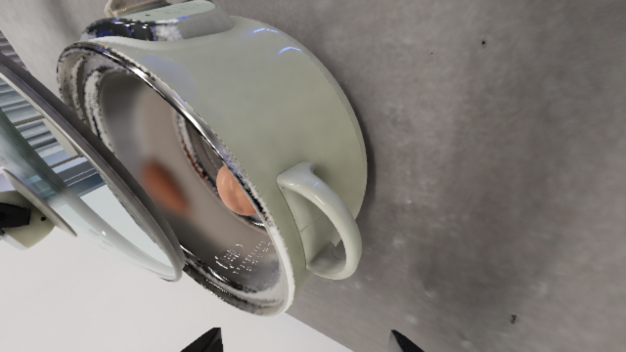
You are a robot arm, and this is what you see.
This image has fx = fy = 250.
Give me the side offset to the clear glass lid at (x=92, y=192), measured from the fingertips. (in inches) From here, 5.1 inches to the left.
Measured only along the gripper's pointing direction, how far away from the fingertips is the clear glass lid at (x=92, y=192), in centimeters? Approx. 6.3 centimeters.
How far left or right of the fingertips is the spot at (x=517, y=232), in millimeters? 166 millimeters to the right.
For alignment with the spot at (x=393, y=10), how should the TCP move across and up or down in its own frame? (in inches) Go 2.2 inches to the right and 5.8 inches up.
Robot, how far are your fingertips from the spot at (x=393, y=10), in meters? Around 0.192 meters to the spot at (x=393, y=10).
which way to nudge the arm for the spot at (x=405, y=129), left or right Easy: right.
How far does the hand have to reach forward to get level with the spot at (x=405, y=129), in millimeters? 127 millimeters ahead.
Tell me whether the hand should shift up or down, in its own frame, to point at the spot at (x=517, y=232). In the end effector's frame, pointing straight at the spot at (x=517, y=232) requires the gripper to move down.
